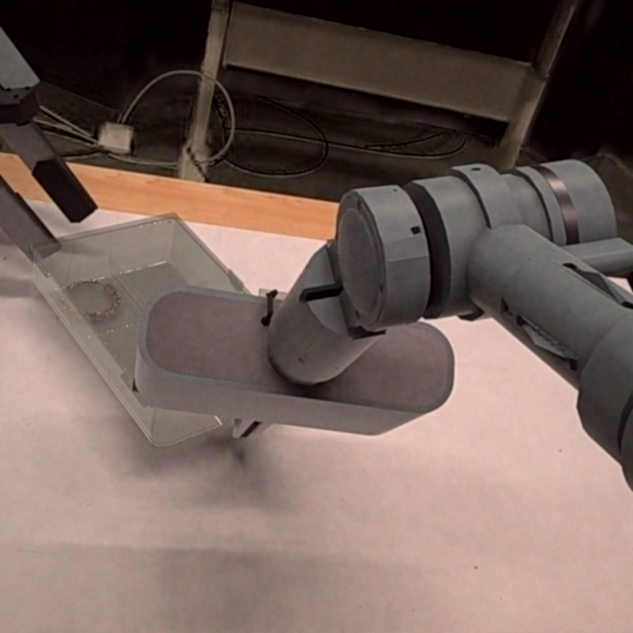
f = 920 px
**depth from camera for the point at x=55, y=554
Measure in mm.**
537

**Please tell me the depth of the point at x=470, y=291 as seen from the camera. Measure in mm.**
313

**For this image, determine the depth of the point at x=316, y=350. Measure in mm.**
380

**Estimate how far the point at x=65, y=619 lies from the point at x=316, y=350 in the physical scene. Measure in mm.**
243

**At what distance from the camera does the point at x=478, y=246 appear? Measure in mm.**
309

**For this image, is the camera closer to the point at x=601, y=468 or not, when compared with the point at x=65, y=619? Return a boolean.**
false

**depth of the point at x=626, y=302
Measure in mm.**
256

